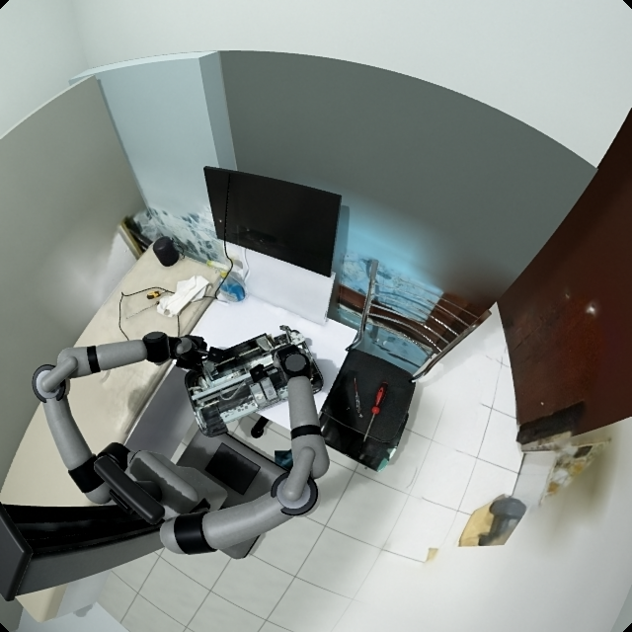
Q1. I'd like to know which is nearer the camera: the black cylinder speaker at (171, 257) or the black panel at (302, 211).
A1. black panel

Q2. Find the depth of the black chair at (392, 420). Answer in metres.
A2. 1.002

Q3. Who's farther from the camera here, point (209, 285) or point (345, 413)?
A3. point (209, 285)

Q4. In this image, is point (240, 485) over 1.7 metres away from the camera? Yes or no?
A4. No

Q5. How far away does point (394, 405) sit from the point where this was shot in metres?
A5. 1.028

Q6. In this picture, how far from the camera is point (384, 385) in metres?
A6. 1.037

